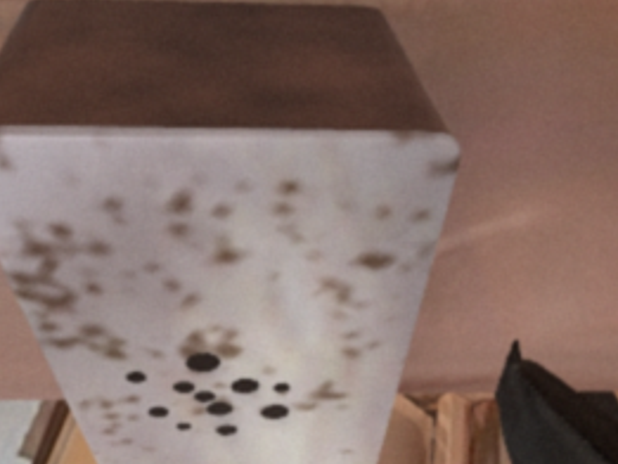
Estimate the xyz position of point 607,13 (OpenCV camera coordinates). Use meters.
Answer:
(0.050, -0.037, 0.100)

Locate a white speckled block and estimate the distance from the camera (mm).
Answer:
(171, 327), 87 mm

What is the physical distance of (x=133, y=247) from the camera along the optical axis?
2.86 inches

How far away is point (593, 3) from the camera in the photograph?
0.321 feet

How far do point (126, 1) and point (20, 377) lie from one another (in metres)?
0.122

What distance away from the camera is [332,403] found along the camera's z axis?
0.110 m

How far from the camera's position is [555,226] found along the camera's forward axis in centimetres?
13.9

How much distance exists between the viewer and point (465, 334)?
168 millimetres

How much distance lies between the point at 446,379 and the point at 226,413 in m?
0.097

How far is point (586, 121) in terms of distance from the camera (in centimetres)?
11.7

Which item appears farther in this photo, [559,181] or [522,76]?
[559,181]

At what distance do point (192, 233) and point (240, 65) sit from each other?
0.077ft

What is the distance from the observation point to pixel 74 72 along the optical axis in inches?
2.62

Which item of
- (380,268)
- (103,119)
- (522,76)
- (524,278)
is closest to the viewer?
(103,119)

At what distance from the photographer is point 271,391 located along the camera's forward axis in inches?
4.12

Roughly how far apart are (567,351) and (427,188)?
131mm

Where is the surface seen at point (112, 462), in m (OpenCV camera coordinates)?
(-0.042, 0.049, 0.119)

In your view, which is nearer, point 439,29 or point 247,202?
point 247,202
